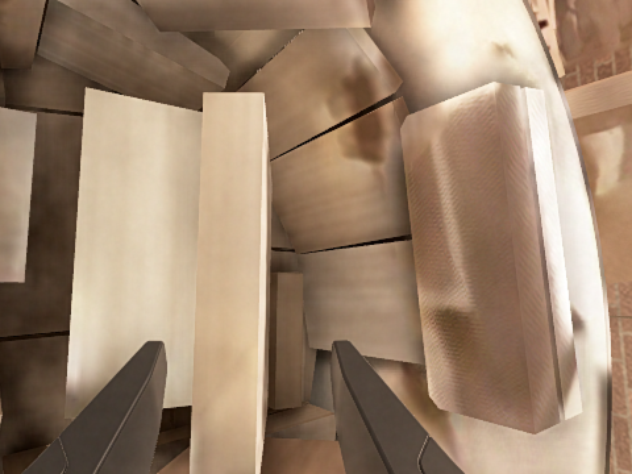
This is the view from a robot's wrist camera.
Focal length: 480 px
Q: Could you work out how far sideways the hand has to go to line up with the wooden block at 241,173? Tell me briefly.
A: Close to 0.002 meters to the left.
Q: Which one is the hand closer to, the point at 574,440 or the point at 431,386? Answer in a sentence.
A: The point at 431,386 is nearer.
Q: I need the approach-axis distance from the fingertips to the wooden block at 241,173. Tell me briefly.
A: Approx. 0.033 meters.
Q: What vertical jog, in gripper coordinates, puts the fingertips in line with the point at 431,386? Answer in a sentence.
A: Move the gripper 0.053 meters down.
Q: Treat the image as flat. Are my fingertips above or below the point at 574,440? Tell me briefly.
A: In the image, the fingertips are above the point at 574,440.
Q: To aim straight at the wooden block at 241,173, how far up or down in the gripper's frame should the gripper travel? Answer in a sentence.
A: It's 0.036 meters up.
